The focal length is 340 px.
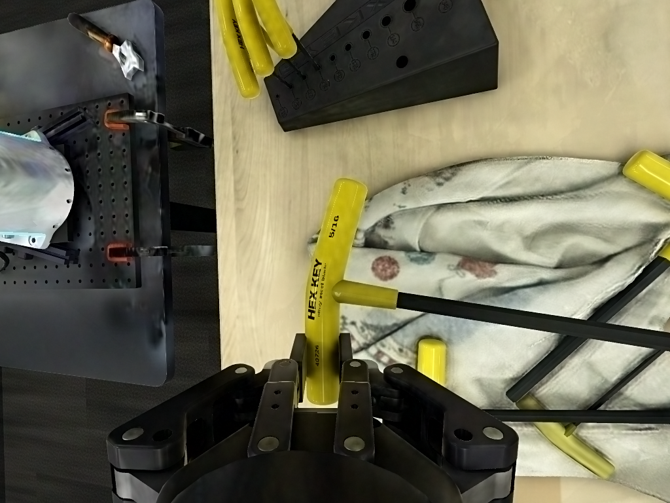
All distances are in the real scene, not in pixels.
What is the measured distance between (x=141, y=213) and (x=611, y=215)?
0.588m

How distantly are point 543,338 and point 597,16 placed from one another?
0.261 metres

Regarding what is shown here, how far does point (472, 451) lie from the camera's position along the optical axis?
0.104 meters

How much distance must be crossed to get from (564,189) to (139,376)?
0.618 metres

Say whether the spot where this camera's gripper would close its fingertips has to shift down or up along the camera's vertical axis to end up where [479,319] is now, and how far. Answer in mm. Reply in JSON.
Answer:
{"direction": "up", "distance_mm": 23}

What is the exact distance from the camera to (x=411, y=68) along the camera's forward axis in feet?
0.903

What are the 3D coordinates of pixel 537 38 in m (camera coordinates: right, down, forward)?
(0.169, -0.177, 0.284)

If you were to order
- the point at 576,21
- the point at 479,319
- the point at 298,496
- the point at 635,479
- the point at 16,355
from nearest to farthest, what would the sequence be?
the point at 298,496 < the point at 479,319 < the point at 635,479 < the point at 576,21 < the point at 16,355

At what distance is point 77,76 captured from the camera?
57.3 centimetres

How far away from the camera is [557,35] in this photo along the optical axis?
11.03 inches

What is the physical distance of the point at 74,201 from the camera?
1.848 feet

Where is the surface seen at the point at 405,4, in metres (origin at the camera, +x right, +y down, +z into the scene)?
(0.058, -0.200, 0.277)

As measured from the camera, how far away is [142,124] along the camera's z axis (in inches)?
21.14

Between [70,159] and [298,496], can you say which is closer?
[298,496]

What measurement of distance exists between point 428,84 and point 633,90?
156 millimetres

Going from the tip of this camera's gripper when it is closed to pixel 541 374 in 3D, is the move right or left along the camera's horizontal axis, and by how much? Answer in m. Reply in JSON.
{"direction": "right", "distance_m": 0.169}

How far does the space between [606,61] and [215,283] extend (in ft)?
4.422

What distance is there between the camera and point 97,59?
560mm

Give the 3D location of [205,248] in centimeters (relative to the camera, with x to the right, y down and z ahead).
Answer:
(-22.3, -0.5, 58.9)

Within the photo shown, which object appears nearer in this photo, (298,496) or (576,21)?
(298,496)

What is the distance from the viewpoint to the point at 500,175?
288 mm

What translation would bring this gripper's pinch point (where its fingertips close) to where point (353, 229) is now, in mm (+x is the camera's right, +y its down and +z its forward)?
(17, -71, -9)

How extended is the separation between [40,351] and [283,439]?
721mm

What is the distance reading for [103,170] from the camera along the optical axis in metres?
0.546

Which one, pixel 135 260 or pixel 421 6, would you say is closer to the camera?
pixel 421 6

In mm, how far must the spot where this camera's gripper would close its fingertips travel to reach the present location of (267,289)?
164

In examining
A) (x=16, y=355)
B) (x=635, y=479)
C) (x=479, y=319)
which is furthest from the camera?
(x=16, y=355)
